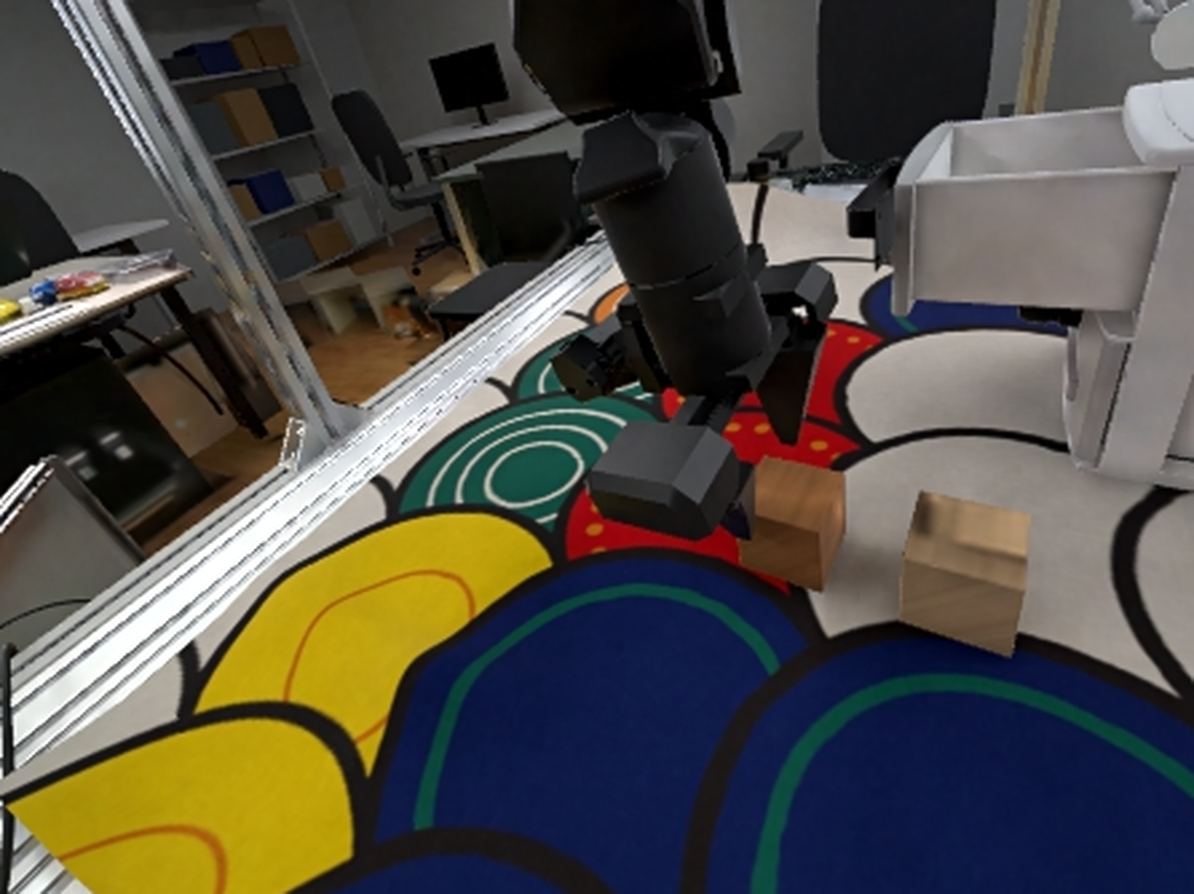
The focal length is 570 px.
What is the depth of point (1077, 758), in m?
0.23
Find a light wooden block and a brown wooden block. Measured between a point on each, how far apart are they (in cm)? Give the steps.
Light wooden block: pixel (957, 563), depth ≈ 26.7 cm
Brown wooden block: pixel (793, 504), depth ≈ 31.8 cm
Difference across the image ≈ 6.4 cm
Depth difference = 31.8 - 26.7 = 5.1 cm
Total distance = √(difference across the image² + depth difference²) = √(6.4² + 5.1²) = 8.2 cm
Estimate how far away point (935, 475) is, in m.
0.38
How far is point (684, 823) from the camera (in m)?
0.24
